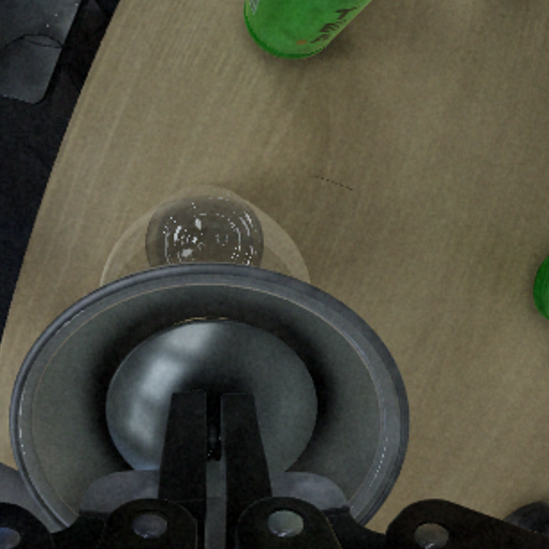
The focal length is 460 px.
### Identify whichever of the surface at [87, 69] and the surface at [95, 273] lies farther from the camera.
The surface at [87, 69] is the more distant one.

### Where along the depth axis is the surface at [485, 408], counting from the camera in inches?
Close to 15.8 inches.

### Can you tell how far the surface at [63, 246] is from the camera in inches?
It's about 12.2 inches away.

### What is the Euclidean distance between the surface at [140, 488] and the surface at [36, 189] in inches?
Roughly 46.4 inches in a straight line.

